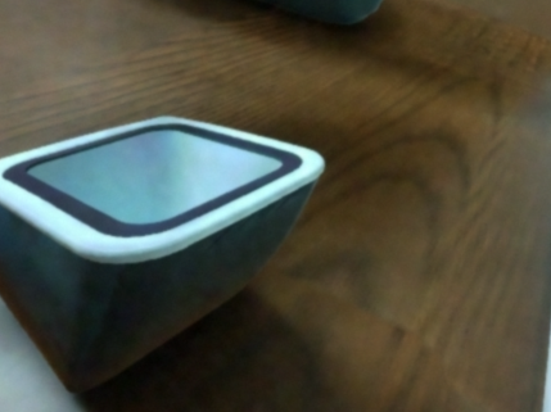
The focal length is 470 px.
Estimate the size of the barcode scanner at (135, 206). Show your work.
Real size ≈ 10.5 cm
Edge pixels: (0, 297), (246, 132)
Apparent size = √((246 - 0)² + (297 - 132)²) = 296 px
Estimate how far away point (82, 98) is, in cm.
31.8
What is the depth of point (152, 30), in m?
0.429
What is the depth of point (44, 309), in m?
0.142
